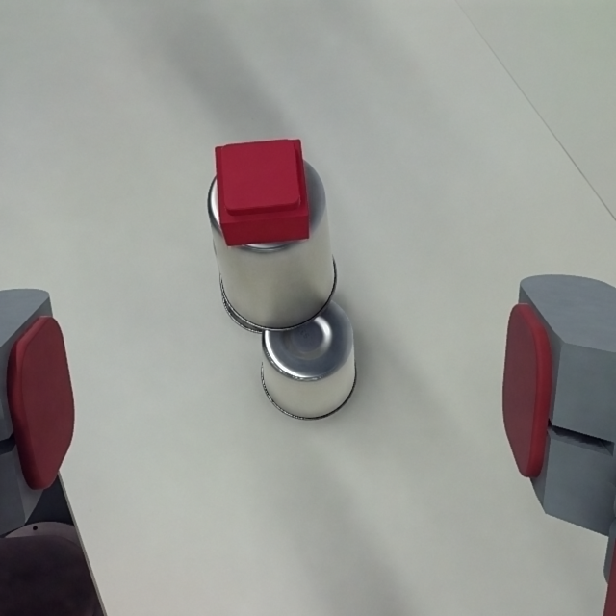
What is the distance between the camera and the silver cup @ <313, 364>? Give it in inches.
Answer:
11.6 in
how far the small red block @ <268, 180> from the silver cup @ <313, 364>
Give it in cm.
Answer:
11.5 cm
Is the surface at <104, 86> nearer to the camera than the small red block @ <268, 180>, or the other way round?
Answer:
the small red block @ <268, 180>
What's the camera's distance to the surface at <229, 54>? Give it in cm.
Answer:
46.0 cm
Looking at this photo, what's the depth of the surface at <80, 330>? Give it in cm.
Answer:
38.9 cm
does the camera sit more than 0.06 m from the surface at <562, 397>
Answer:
yes
